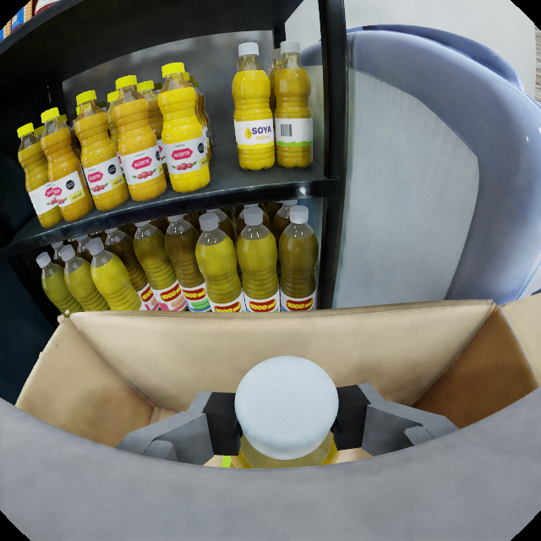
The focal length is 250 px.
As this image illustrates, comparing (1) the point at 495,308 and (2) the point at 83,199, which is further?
(2) the point at 83,199

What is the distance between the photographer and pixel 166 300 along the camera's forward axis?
1.906 ft

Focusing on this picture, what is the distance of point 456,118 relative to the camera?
13.2cm

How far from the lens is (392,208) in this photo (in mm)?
267

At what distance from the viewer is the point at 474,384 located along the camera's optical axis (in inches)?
5.53

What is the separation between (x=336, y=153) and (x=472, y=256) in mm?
247

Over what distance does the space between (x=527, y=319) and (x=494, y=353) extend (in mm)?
36

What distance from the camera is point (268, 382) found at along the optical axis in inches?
2.76

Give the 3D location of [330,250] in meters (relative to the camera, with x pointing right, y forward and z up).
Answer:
(0.108, 0.441, 0.036)

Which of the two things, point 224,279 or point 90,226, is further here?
point 224,279

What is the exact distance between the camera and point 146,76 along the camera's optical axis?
50.3 centimetres

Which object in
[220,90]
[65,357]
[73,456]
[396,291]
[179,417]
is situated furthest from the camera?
[220,90]

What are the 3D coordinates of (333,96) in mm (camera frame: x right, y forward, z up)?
(86, 274, 236)

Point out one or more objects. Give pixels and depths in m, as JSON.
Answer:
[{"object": "litre oil bottle", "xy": [302, 292], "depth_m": 0.505}, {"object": "tall oil bottle", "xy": [290, 74], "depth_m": 0.298}, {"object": "yellow capped oil bottle", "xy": [129, 120], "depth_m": 0.262}]

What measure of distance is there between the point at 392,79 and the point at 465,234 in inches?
7.18

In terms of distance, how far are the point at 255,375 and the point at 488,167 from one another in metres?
0.20

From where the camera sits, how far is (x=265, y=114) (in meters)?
0.34

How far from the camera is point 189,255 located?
508 millimetres
